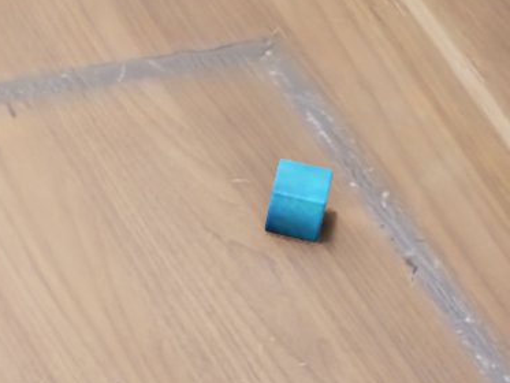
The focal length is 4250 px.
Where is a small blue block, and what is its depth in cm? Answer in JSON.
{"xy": [291, 219], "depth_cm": 221.3}
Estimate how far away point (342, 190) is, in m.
2.256
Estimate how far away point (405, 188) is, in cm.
226.4
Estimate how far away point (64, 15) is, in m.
2.342
